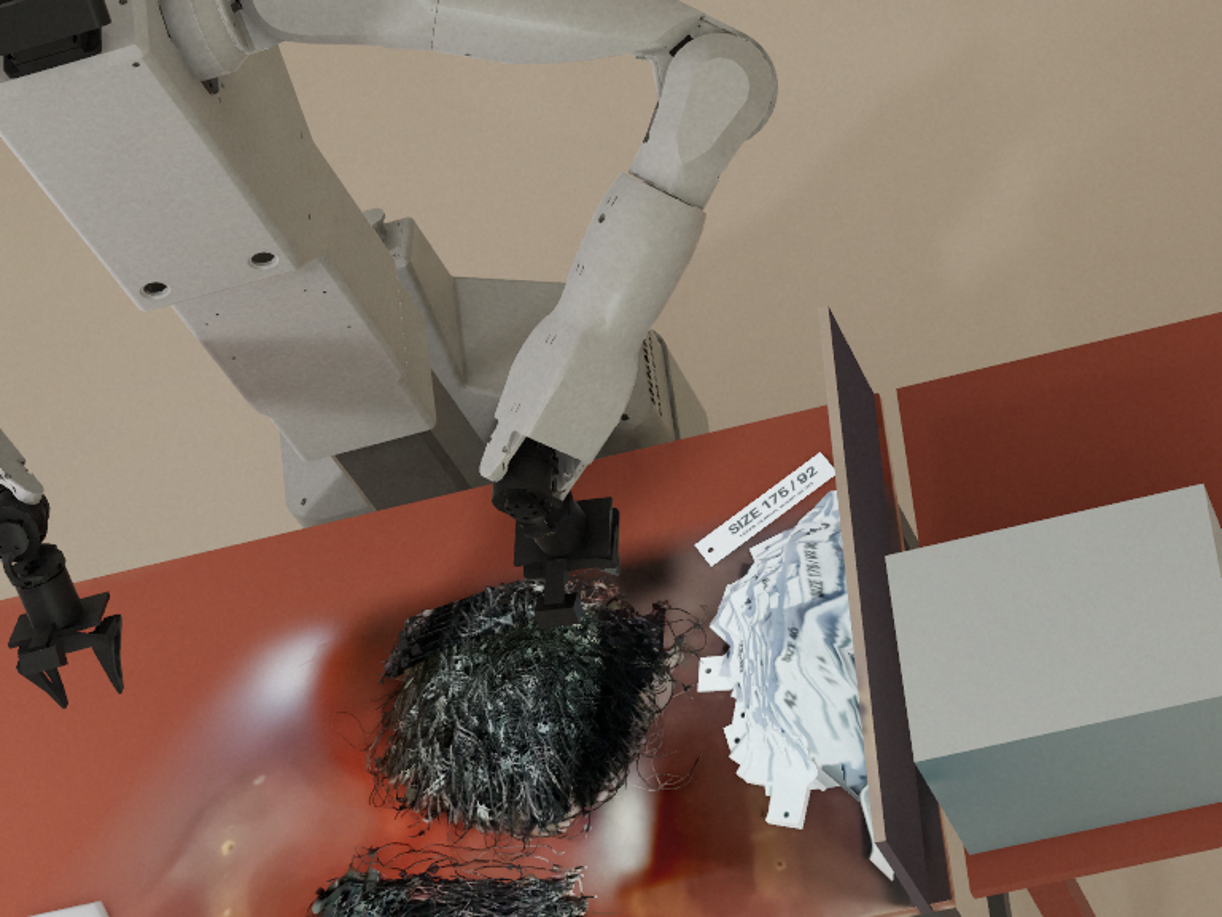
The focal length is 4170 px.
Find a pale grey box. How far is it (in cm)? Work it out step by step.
Location: (1027, 744)
Edge pixels: (1041, 520), (1105, 826)
Span in the image = √((1105 − 1041)² + (826 − 520)²) = 313 px
Actual span ≈ 32.7 cm
Depth = focal length × actual span / span in the image = 4170 × 32.7 / 313 = 435.7 cm
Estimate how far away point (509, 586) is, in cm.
456.4
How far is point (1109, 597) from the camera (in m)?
4.082
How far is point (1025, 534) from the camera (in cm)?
414.3
